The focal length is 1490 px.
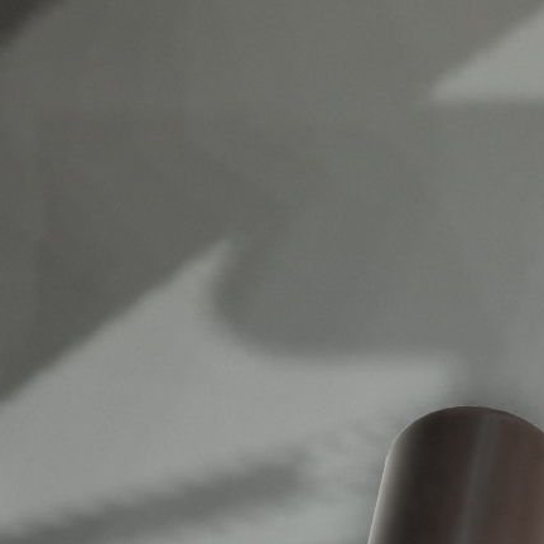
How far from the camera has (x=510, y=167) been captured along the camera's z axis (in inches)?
4.80

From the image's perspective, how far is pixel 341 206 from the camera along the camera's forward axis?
120mm

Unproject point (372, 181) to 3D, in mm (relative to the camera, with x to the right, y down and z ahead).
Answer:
(8, -7, 122)

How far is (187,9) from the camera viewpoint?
137 mm

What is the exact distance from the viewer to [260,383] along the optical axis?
0.359 ft

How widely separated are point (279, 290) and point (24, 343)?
0.020m

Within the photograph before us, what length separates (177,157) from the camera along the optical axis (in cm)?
12.5

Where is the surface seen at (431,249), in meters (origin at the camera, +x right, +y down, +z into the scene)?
(0.012, -0.002, 0.117)

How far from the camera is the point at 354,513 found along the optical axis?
0.102 meters

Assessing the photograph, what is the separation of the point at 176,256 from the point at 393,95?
2.5 centimetres

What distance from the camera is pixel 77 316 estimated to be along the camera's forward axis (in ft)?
0.376

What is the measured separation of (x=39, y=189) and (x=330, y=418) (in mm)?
33

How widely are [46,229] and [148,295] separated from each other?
0.011m

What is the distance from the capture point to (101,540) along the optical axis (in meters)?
0.102

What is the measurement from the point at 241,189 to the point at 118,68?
0.018 meters

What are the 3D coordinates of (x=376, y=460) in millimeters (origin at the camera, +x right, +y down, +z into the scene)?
(7, 13, 104)

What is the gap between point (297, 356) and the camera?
111mm
